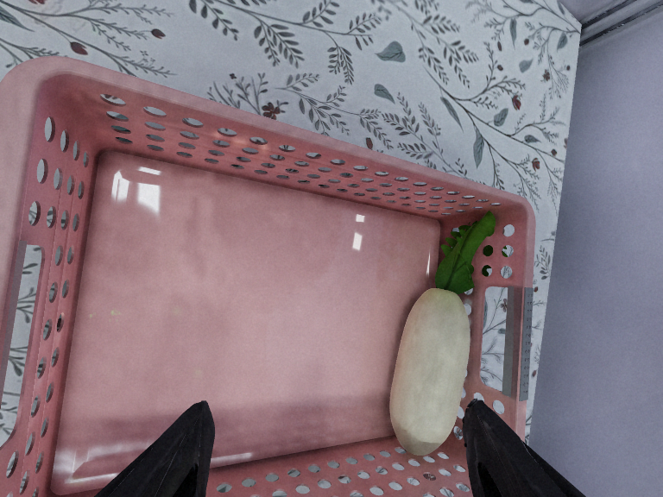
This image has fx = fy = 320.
Operator: distance from camera to the pink plastic basket seen at (x=306, y=298)?
[1] 33.6 cm
[2] 24.0 cm
Robot: 2
Operator: Would the spot at pixel (x=511, y=378) be more than 10 cm from the camera in this shot?
[1] Yes
[2] No
Robot: 1
Operator: Okay, how far behind the spot at pixel (x=262, y=272) does the spot at pixel (x=362, y=410) sit?
[1] 1.7 cm
[2] 3.6 cm
Robot: 2
